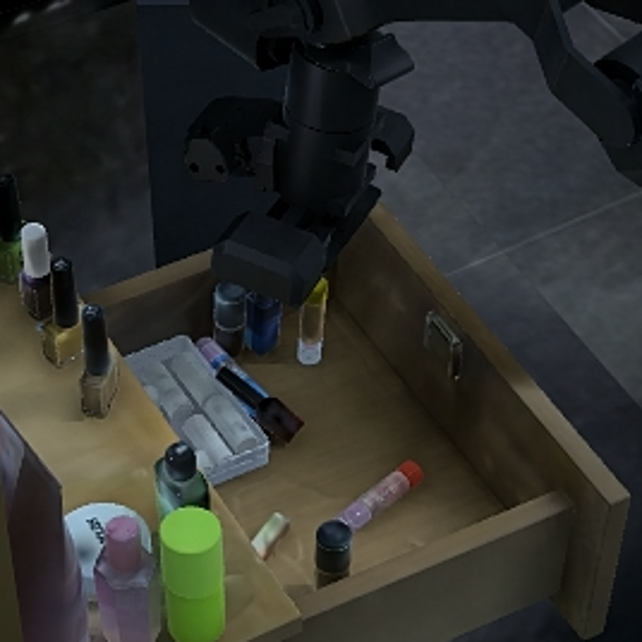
The pink perfume bottle at 118,597 closer than 3 feet to the lens? (Y/N)
=> N
What depth would a depth sensor at the camera report for the spot at pixel 343,149 in feet? Number only.
=> 5.3
If I'm looking through this camera, how far away is the spot at pixel 576,243 in feet? Number only.
=> 8.8
which of the spot at pixel 238,267 and the spot at pixel 171,173 does the camera see from farther away
=> spot at pixel 171,173
Tell me the distance between the spot at pixel 238,267 and the spot at pixel 171,173. Measure in feet. Number only.
=> 1.6
How much is the distance from the pink perfume bottle at 118,597 to the spot at pixel 576,243 in feet? Number only.
=> 4.2
In terms of depth, which comes first from the camera: the spot at pixel 382,334 or the spot at pixel 561,245?
=> spot at pixel 382,334
Please tell me the depth of the spot at pixel 463,259 as seen from the camera. Measure in feet. Number only.
=> 8.7
